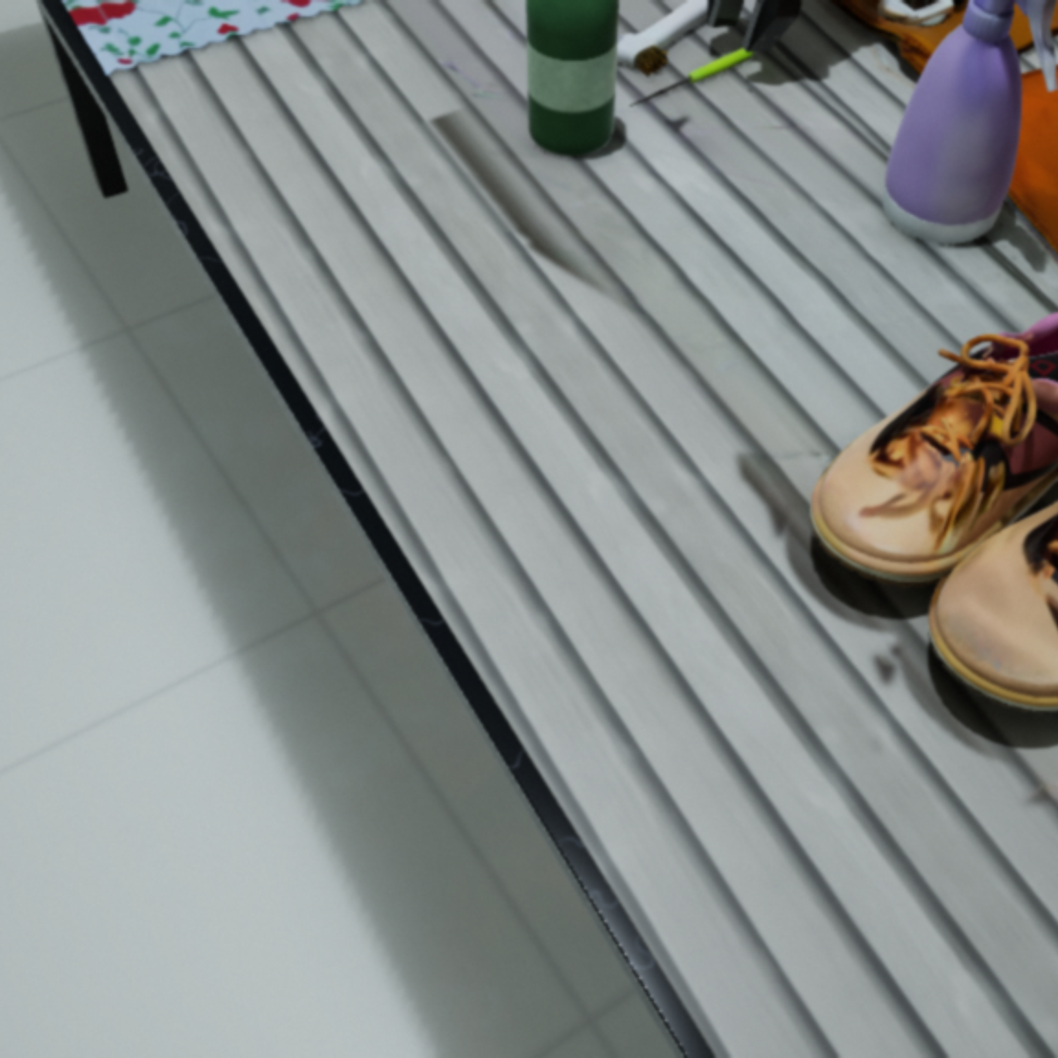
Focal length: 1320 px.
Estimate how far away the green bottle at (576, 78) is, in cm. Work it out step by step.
True size ≈ 6.2 cm
Edges: (527, 78), (614, 78)
Apparent size = 614 - 527 = 87 px
Distance from the camera = focal length × true size / apparent size = 1320 × 6.2 / 87 = 94.1 cm
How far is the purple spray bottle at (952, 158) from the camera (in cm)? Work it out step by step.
True size ≈ 13.9 cm
Edges: (931, 242), (982, 40)
Apparent size = √((982 - 931)² + (242 - 40)²) = 208 px
Distance from the camera = focal length × true size / apparent size = 1320 × 13.9 / 208 = 88.2 cm
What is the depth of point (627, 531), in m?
0.756
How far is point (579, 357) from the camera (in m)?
0.842
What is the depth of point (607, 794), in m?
0.653
